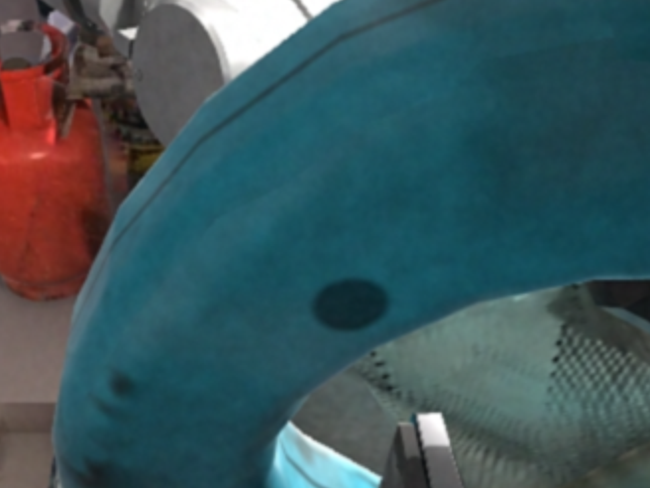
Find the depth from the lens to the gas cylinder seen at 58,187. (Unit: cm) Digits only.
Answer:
153.8
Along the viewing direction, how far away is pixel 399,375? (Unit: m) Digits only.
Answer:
0.204
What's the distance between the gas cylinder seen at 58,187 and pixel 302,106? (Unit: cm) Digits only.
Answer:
154.9
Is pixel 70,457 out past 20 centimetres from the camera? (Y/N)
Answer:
N
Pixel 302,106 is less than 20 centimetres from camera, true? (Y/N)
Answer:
Y
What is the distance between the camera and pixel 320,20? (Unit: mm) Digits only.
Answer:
91
